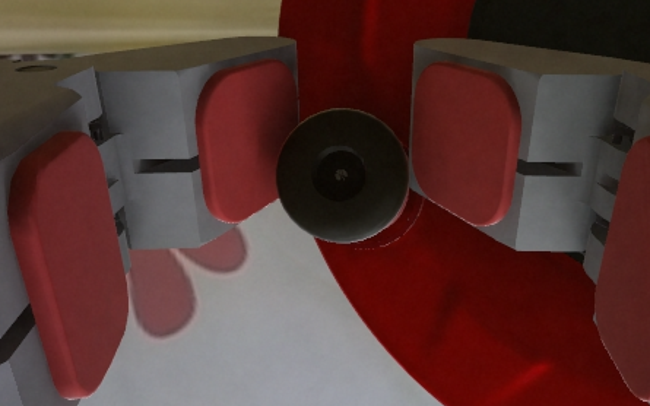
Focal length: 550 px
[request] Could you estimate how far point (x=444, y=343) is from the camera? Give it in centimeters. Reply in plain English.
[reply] The estimated depth of point (x=444, y=343) from the camera is 14.5 cm.
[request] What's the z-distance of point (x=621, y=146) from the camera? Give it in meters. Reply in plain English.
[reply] Along the camera's viewing axis, point (x=621, y=146) is 0.089 m out.
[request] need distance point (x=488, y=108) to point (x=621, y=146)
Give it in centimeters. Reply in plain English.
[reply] From point (x=488, y=108) to point (x=621, y=146) it is 2.4 cm.
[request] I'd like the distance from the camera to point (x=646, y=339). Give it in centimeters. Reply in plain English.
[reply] From where the picture was taken, point (x=646, y=339) is about 6.3 cm away.
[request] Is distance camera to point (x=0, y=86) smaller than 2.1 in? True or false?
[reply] false
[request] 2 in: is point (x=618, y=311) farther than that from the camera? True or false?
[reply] true
